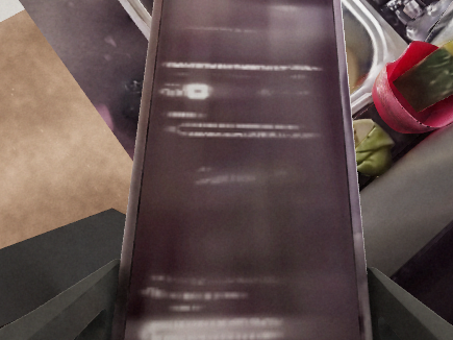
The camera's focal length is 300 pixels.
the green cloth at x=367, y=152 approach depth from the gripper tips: 322 mm.
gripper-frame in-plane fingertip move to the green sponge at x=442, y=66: Right by 270 mm; up by 24 mm.
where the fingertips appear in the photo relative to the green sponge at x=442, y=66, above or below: Below.
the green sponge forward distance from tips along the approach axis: 358 mm.
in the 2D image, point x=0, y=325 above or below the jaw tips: Below.
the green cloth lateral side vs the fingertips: Right.
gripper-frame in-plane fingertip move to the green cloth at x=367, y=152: Right by 166 mm; down by 96 mm.
